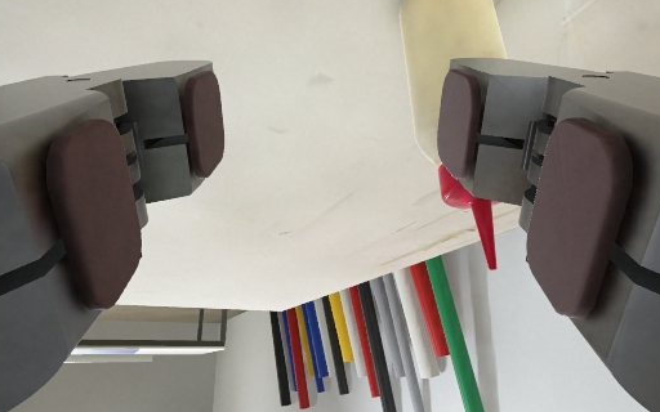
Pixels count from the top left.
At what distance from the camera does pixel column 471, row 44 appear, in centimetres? About 20.3cm
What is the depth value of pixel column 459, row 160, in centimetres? About 11.9cm
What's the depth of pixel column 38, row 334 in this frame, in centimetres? About 5.5cm
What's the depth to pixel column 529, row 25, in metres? About 0.269m
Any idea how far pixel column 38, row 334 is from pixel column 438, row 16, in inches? About 8.6in
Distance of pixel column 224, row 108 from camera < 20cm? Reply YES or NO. NO
